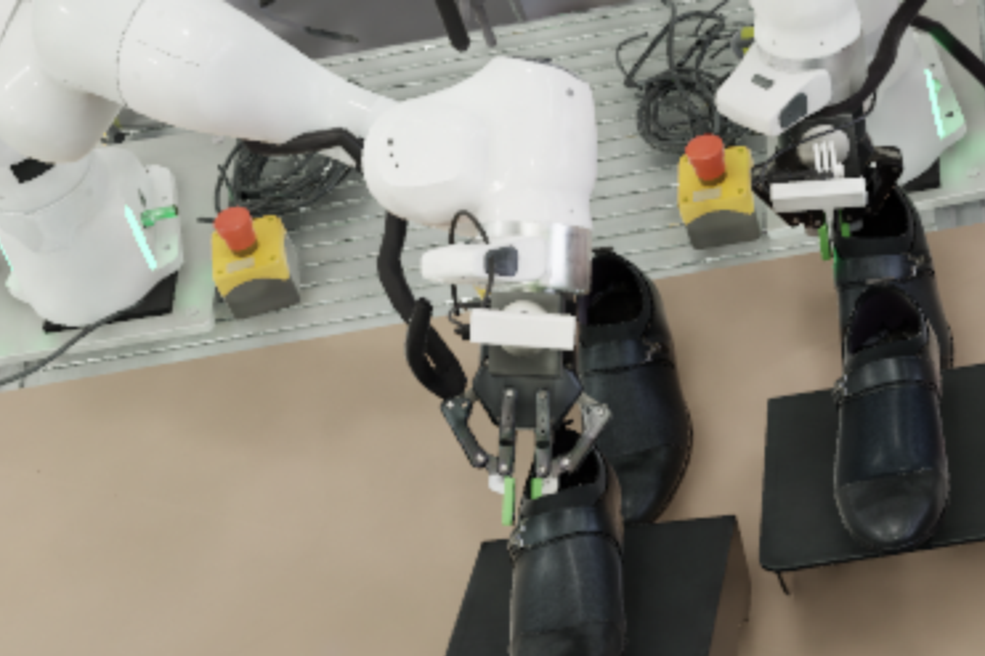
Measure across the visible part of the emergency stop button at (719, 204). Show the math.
Physical size ≈ 11.1 cm
Opposite edges: (708, 135), (726, 244)
Size in the image = √((726 − 708)² + (244 − 135)²) = 110 px
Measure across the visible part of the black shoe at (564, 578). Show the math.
Physical size ≈ 8.4 cm
Opposite edges: (512, 580), (620, 577)
Size in the image = √((620 − 512)² + (580 − 577)²) = 108 px
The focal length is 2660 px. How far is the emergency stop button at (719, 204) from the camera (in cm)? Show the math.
Distance = focal length × physical size ÷ size in the image = 2660 × 11.1 ÷ 110 = 268.4 cm
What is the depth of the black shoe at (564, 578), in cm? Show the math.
Distance = focal length × physical size ÷ size in the image = 2660 × 8.4 ÷ 108 = 206.9 cm
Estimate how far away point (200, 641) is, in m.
2.26
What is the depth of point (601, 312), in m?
2.37
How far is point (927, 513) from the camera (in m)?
1.99
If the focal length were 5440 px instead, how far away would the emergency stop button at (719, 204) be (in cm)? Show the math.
Distance = focal length × physical size ÷ size in the image = 5440 × 11.1 ÷ 110 = 548.9 cm
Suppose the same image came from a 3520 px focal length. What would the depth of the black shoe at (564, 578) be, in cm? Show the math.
Distance = focal length × physical size ÷ size in the image = 3520 × 8.4 ÷ 108 = 273.8 cm
